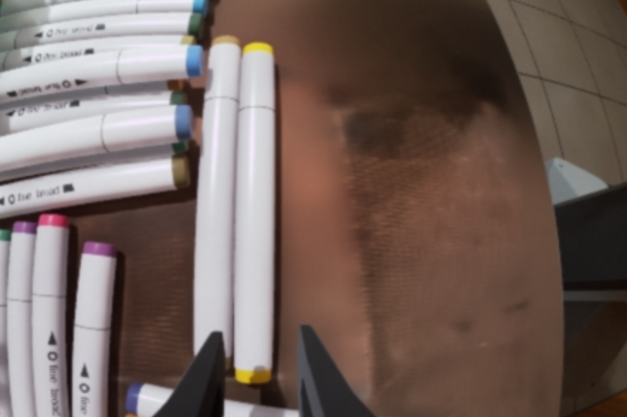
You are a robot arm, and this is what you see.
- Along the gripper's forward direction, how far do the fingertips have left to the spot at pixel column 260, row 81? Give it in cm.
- 9.5 centimetres
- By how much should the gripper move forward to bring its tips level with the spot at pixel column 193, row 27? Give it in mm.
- 120 millimetres
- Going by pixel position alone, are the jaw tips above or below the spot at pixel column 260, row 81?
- below
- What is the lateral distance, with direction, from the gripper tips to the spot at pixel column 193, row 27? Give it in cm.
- 3.4 centimetres left
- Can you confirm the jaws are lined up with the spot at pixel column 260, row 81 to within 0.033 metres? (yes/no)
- no
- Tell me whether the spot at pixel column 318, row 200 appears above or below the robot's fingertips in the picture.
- above
